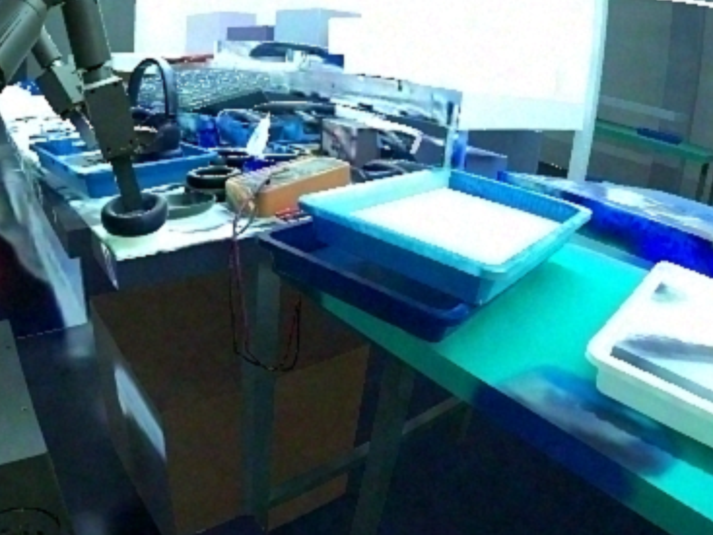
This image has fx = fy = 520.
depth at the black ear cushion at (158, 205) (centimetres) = 59.3
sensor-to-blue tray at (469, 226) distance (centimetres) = 62.1
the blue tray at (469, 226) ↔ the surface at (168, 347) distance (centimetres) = 60.3
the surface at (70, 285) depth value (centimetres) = 163.3
